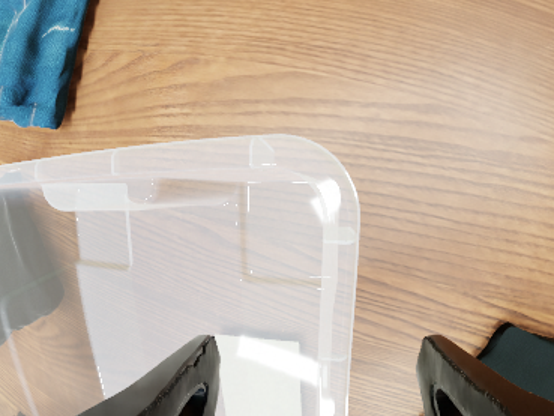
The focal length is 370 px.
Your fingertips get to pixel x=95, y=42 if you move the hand 198 mm left, 115 mm up and 231 mm forward.
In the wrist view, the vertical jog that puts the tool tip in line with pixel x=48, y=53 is 112 mm up.
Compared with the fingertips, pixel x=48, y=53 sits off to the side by 229 mm left.
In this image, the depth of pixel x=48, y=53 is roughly 230 mm.
